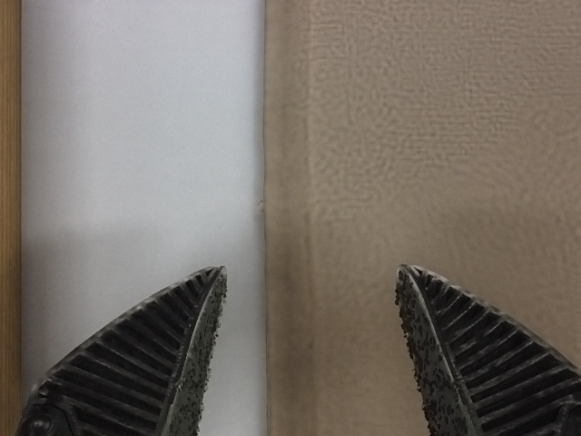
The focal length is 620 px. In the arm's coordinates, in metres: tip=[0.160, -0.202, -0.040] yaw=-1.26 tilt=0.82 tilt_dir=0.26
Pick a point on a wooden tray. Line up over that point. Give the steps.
Wooden tray: at (17, 285)
Spot straight below the gripper: (303, 275)
Error right in the picture ≈ -0.083 m
Error up in the picture ≈ -0.003 m
Picture right, in the arm's axes = (cos(yaw), sin(yaw)) = (cos(-1.26), sin(-1.26)) = (0.306, -0.952)
Picture up, in the arm's axes = (-sin(yaw), cos(yaw)) = (0.952, 0.306)
Move = error right × picture right + error up × picture up = -0.083 × (0.306, -0.952) + (-0.003) × (0.952, 0.306) = (-0.028, 0.078) m
Goal = tip + move = (0.160, -0.202) + (-0.028, 0.078) = (0.132, -0.124) m
Distance to move = √((-0.028)² + 0.078²) = 0.083 m
Lined up already (within 0.02 m)? 0.083 ≥ 0.02, so no
